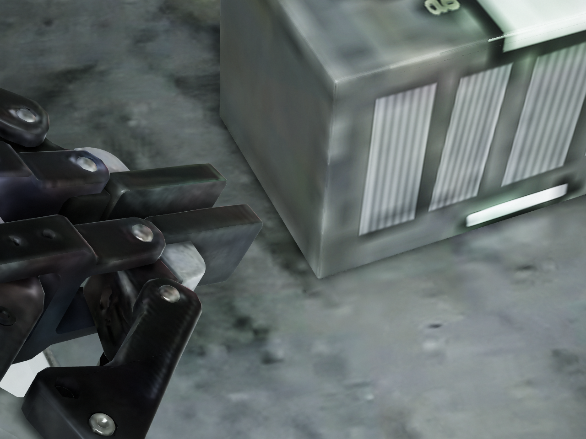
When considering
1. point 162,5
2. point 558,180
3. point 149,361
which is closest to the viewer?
point 149,361

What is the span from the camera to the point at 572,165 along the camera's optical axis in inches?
18.30

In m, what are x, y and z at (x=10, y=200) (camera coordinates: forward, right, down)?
(0.299, -0.061, -0.004)

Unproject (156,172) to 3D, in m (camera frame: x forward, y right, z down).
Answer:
(0.336, -0.033, -0.011)

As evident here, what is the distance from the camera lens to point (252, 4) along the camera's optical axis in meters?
0.433

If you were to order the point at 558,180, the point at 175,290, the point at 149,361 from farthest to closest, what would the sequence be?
1. the point at 558,180
2. the point at 175,290
3. the point at 149,361

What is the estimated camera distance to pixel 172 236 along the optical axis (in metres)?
0.319

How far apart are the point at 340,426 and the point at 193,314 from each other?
0.129m

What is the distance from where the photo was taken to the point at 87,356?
426 mm

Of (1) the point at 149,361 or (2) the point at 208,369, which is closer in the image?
(1) the point at 149,361

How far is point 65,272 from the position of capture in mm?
287

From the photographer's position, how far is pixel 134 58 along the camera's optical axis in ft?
1.712

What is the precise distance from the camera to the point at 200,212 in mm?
332

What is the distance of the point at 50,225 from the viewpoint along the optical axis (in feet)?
0.939

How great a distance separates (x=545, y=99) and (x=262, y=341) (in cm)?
11.7

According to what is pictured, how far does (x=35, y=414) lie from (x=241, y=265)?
0.659ft

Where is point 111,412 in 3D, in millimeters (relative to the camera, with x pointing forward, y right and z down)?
(259, -34, 36)

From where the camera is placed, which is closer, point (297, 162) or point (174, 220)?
point (174, 220)

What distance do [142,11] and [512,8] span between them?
0.181 m

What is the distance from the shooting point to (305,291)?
44.7 centimetres

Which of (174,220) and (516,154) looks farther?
(516,154)

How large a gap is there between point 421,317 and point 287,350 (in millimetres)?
45

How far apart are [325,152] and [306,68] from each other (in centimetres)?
2.5
